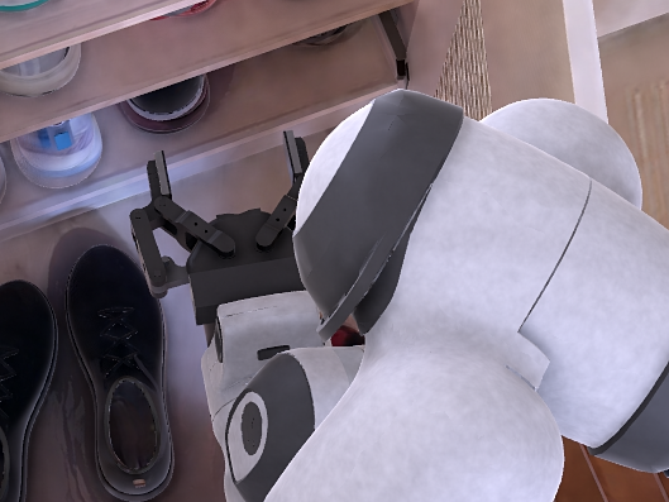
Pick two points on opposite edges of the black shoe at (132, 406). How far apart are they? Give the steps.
Physical size ≈ 25.3 cm
Endpoints: (99, 244), (152, 498)
Apparent size = √((152 - 99)² + (498 - 244)²) = 259 px
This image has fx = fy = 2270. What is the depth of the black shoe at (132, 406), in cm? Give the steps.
Distance = focal length · physical size / apparent size = 2270 · 25.3 / 259 = 221.7 cm
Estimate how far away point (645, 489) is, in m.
1.829
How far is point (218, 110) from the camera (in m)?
2.237
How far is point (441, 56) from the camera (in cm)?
189.8
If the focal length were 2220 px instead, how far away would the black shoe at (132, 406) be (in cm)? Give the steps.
Distance = focal length · physical size / apparent size = 2220 · 25.3 / 259 = 216.9 cm
